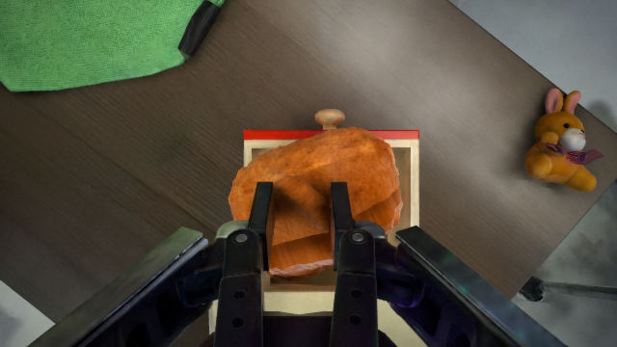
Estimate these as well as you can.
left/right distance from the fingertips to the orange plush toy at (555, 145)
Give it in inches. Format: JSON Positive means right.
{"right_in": 7.5}
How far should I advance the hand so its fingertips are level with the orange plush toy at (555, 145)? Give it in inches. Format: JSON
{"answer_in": 4.4}
